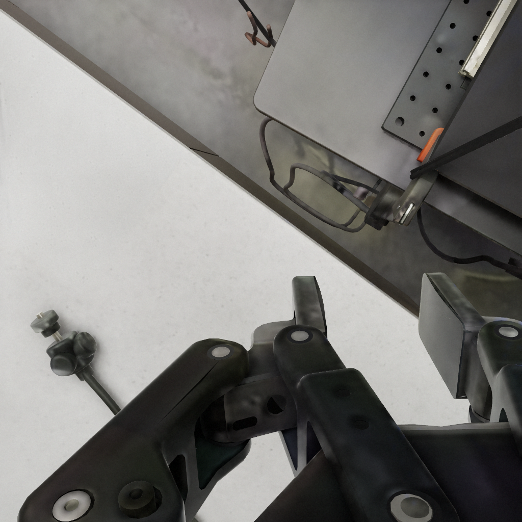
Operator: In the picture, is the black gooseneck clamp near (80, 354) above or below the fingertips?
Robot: below
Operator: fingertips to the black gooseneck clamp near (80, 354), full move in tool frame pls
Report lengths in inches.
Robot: left 8.0 inches; down 7.6 inches; forward 11.6 inches
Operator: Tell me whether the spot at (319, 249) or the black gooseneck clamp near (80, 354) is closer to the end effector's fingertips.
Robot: the spot at (319, 249)
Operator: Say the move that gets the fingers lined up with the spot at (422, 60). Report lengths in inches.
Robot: right 4.9 inches; up 2.6 inches
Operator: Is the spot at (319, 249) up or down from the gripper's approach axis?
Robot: down
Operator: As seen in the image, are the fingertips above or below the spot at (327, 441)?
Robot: above
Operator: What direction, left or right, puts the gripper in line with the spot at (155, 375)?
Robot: left
